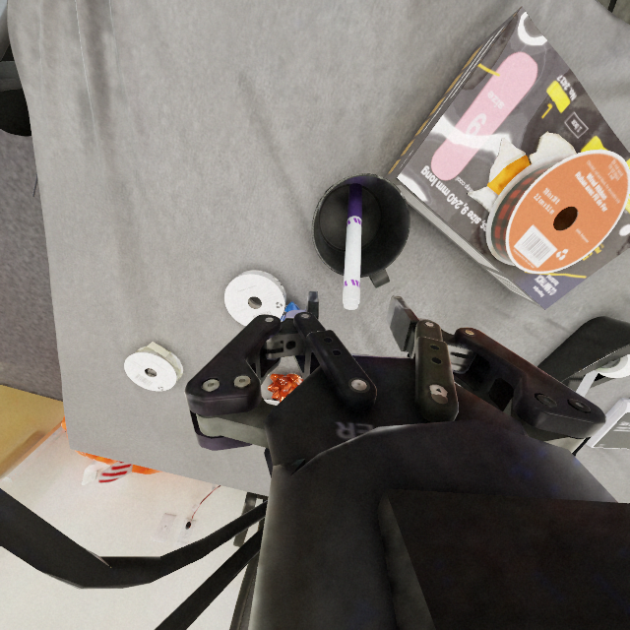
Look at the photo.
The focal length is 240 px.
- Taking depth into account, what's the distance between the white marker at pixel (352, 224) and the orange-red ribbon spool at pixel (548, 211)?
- The distance is about 0.167 metres.
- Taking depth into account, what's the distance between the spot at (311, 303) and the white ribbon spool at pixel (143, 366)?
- The distance is about 0.373 metres.
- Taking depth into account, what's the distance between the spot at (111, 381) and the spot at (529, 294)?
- The distance is about 0.651 metres.
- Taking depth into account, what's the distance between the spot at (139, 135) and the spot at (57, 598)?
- The distance is about 1.860 metres.
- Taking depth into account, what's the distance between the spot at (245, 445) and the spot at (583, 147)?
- The distance is about 0.346 metres.
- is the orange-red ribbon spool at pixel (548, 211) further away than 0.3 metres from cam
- no
